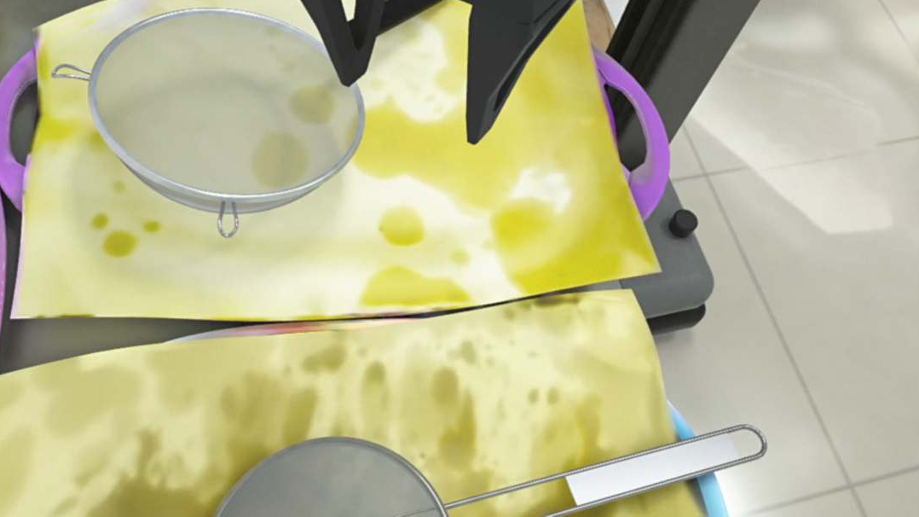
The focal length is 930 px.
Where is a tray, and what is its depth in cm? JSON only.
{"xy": [234, 332], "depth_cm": 65.2}
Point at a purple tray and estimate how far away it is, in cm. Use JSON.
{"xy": [651, 183], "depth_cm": 75.9}
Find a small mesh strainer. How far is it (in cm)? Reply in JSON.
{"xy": [292, 492], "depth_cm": 56.6}
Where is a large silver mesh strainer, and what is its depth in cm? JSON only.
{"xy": [218, 73], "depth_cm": 75.2}
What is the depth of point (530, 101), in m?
0.798
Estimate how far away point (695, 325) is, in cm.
156.3
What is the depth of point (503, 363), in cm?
66.2
